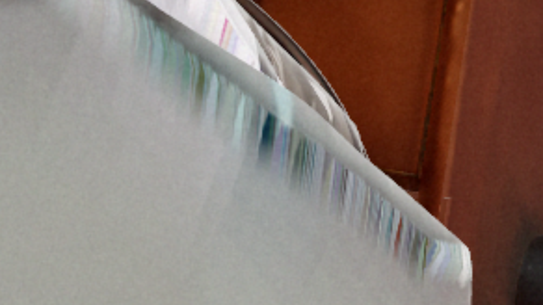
[INFO] the point at [235, 235] observed depth: 26 cm
[INFO] camera depth of the point at [142, 298]: 23 cm
[INFO] the point at [238, 218] observed depth: 26 cm
[INFO] estimated depth of the point at [149, 110]: 23 cm
[INFO] the point at [238, 218] ↔ the point at [145, 56] distance: 4 cm
[INFO] the point at [149, 110] / the point at [235, 235] distance: 4 cm
